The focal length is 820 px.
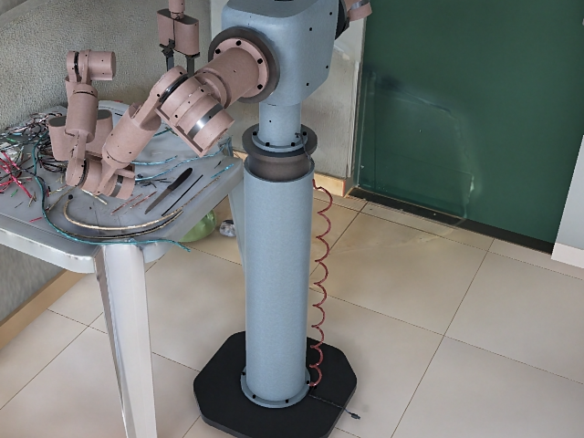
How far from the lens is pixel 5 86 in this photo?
7.725 ft

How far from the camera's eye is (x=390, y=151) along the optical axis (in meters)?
3.324

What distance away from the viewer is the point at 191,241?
10.265ft

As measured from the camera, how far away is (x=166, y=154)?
2327 mm

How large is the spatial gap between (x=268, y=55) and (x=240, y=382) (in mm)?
1164

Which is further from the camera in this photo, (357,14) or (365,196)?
(365,196)

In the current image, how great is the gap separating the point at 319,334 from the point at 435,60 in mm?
1100

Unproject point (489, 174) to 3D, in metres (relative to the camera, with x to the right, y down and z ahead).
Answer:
(0.761, -0.170, 3.171)

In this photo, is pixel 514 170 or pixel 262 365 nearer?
pixel 262 365

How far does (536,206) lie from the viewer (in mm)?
3150

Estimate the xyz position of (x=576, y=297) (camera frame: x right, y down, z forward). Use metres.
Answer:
(1.013, 0.281, 2.935)

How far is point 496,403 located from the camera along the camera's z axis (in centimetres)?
251.2

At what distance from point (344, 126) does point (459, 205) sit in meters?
0.563

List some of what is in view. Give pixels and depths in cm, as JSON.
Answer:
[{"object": "knife", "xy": [188, 171], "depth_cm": 222.8}, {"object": "beige cable", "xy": [116, 228], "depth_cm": 202.2}]

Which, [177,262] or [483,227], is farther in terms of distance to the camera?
[483,227]

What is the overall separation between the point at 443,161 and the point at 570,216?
530mm

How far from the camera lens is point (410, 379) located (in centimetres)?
258.7

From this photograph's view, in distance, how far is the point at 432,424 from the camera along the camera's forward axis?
2.438 meters
